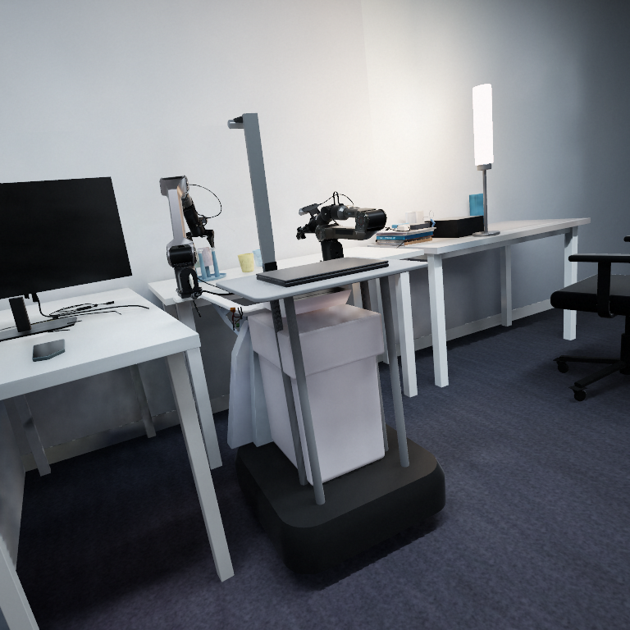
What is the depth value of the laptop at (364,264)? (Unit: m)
1.20 meters
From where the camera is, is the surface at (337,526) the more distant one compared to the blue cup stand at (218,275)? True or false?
false
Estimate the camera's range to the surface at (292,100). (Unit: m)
2.28 meters
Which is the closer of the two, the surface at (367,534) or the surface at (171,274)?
the surface at (367,534)
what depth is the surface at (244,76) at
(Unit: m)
2.15 meters
